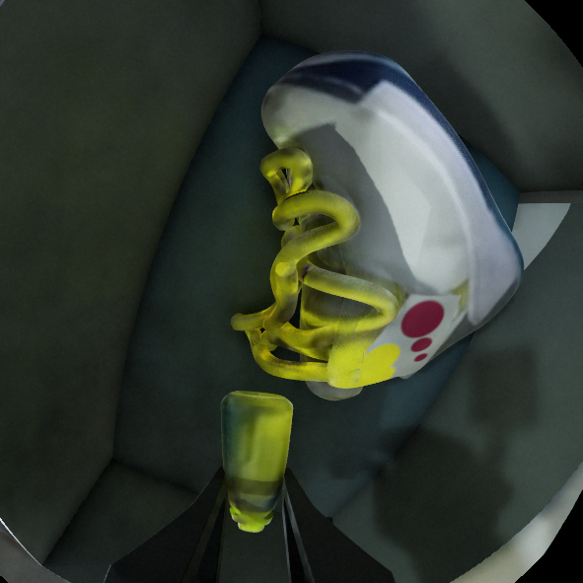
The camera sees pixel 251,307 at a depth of 138 millimetres.
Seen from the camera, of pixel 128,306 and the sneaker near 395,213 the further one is pixel 128,306.
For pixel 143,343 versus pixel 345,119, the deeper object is pixel 143,343.
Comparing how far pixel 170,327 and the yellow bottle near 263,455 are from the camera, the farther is pixel 170,327.
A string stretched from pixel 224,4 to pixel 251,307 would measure 144 millimetres.
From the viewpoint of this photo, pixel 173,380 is 142 millimetres away.
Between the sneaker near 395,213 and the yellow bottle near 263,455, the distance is 99 millimetres.
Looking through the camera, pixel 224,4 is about 58 millimetres away.
